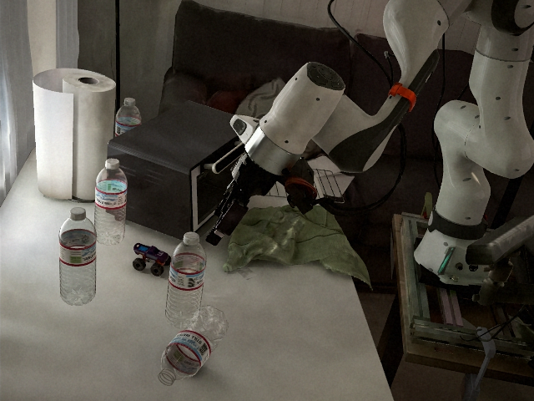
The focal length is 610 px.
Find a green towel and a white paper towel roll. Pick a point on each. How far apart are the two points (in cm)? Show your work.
Green towel: at (289, 246), depth: about 143.1 cm
White paper towel roll: at (66, 166), depth: about 141.6 cm
Difference in the image plane: about 55.0 cm
Depth difference = 143.1 - 141.6 = 1.5 cm
Total distance = sqrt(difference in the image plane^2 + depth difference^2) = sqrt(55.0^2 + 1.5^2) = 55.0 cm
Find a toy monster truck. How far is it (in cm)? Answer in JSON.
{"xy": [148, 251], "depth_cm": 127.6}
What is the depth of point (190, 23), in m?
2.696
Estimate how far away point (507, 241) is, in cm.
88.7
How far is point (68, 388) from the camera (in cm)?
98.9
